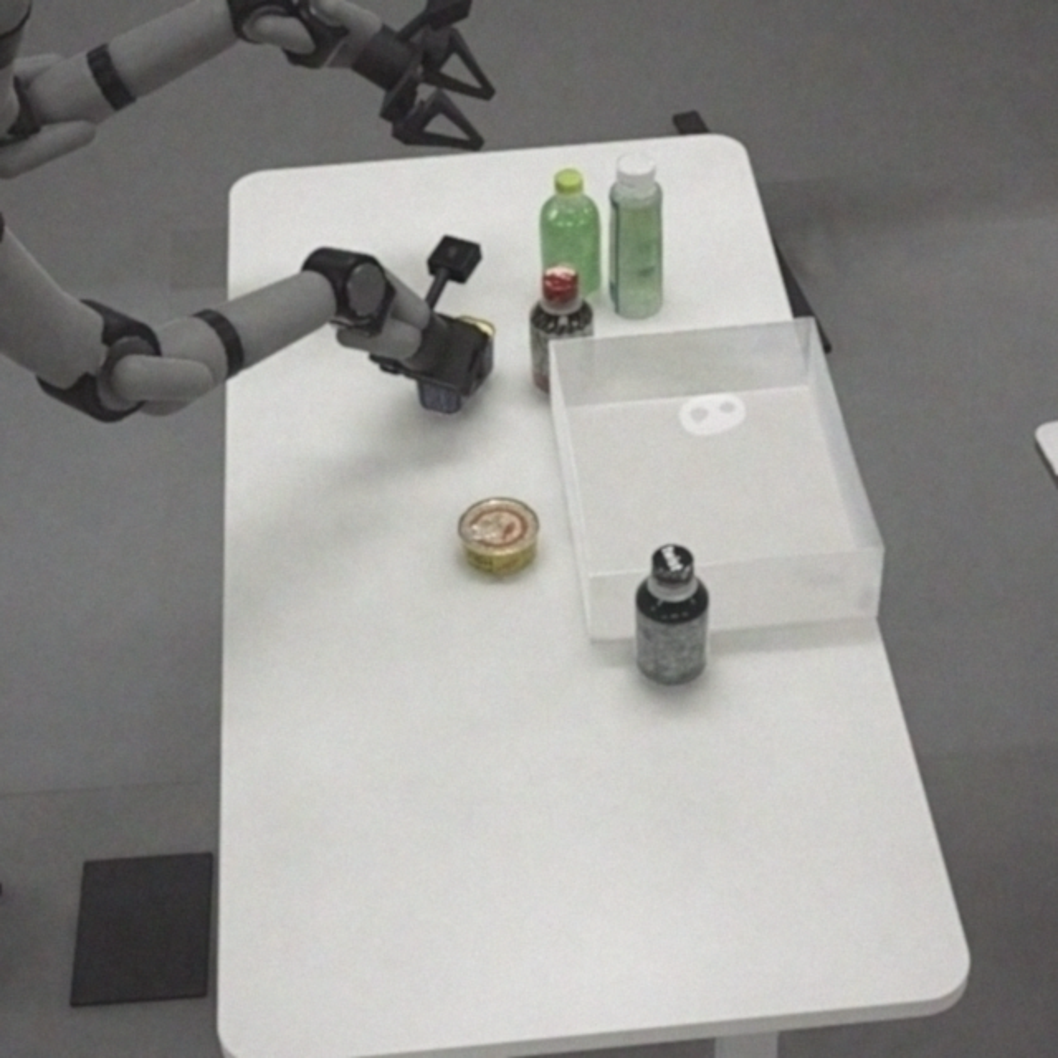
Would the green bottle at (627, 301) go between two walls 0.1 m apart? Yes
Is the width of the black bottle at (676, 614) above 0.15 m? No
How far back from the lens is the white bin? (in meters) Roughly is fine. The depth of the white bin is 2.2 m.
